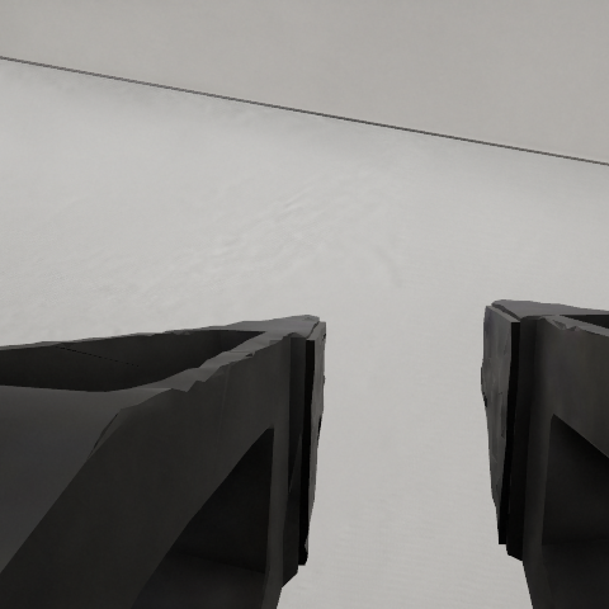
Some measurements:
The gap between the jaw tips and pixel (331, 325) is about 31.7 cm.
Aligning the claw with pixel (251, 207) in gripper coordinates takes 7.5 cm left and 7.7 cm down.
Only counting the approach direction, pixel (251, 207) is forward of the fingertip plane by 34.7 cm.
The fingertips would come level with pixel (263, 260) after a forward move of 31.9 cm.
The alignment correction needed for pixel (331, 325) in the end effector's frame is 3.1 cm left and 12.1 cm down.
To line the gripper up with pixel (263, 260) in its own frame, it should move 6.7 cm left and 9.7 cm down.
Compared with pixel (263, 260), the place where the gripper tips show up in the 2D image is lower.
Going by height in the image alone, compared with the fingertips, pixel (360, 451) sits lower.
